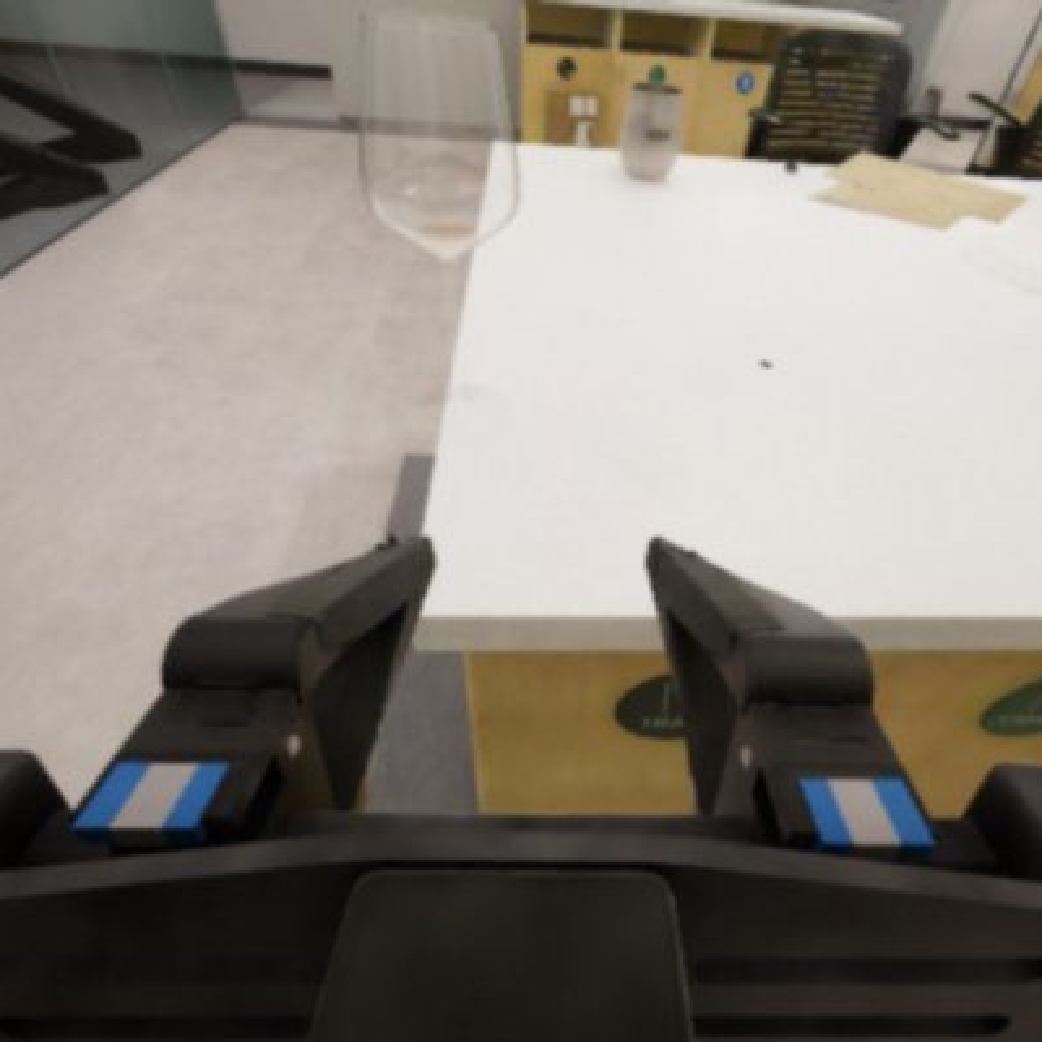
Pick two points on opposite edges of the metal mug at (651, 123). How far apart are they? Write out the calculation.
True size ≈ 13.4 cm
Endpoints: (651, 83), (651, 181)
Apparent size = 181 - 83 = 98 px
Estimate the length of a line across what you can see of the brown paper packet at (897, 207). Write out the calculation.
True size ≈ 20.2 cm
Endpoints: (816, 192), (958, 219)
Apparent size = √((958 - 816)² + (219 - 192)²) = 145 px
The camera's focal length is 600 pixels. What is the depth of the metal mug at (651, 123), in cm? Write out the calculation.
Distance = focal length × true size / apparent size = 600 × 13.4 / 98 = 82.0 cm
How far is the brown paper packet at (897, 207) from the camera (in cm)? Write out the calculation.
Distance = focal length × true size / apparent size = 600 × 20.2 / 145 = 83.6 cm
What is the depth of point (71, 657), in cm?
127.5
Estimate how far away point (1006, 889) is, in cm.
6.0
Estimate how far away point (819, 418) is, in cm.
47.7
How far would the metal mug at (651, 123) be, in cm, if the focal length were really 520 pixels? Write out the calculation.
Distance = focal length × true size / apparent size = 520 × 13.4 / 98 = 71.1 cm
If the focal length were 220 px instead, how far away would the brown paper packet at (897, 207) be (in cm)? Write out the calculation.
Distance = focal length × true size / apparent size = 220 × 20.2 / 145 = 30.6 cm
